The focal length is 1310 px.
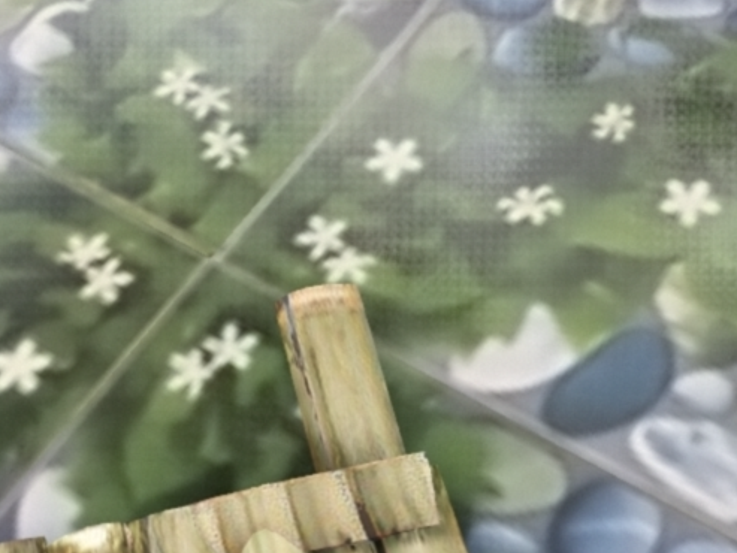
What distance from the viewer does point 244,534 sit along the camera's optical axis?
0.41m

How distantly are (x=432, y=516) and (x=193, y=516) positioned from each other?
0.08 m

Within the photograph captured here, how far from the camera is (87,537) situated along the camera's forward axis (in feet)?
1.36

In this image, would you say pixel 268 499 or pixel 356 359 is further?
pixel 356 359

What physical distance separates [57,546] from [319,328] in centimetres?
12.1

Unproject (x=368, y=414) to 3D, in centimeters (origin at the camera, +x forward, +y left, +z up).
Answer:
(45.7, 0.0, -4.8)

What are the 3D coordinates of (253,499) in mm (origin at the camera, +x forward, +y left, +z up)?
(417, 37, -71)

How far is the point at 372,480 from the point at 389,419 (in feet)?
0.15

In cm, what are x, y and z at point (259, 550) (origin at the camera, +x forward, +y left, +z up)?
(40.9, 3.4, -8.6)

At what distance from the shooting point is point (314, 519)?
0.41 metres

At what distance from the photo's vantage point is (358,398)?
460 millimetres

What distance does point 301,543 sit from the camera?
411mm

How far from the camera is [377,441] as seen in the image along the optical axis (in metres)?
0.45

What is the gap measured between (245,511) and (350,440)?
0.05 m

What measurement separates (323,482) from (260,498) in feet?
0.07

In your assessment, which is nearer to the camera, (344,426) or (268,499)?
(268,499)

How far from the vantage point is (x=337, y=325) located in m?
0.48

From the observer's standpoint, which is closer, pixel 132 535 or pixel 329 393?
pixel 132 535

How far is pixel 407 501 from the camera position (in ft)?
1.35

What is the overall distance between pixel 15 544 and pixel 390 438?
13.0 cm

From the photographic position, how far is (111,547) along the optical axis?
1.352 ft
